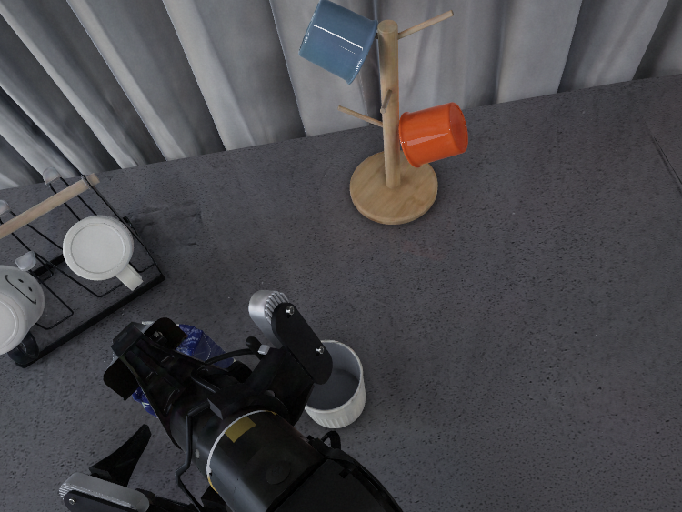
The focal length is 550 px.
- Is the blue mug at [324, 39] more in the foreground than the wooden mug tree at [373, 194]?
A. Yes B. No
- A. Yes
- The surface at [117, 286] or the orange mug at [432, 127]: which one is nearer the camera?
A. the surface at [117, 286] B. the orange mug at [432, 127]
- B. the orange mug at [432, 127]
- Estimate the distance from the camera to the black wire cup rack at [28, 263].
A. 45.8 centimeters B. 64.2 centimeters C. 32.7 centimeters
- B. 64.2 centimeters
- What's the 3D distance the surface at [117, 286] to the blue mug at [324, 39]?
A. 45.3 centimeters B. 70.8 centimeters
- A. 45.3 centimeters
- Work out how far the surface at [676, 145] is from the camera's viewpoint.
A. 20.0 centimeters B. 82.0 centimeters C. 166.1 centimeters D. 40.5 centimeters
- B. 82.0 centimeters
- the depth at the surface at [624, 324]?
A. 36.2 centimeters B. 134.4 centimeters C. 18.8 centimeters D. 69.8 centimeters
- D. 69.8 centimeters
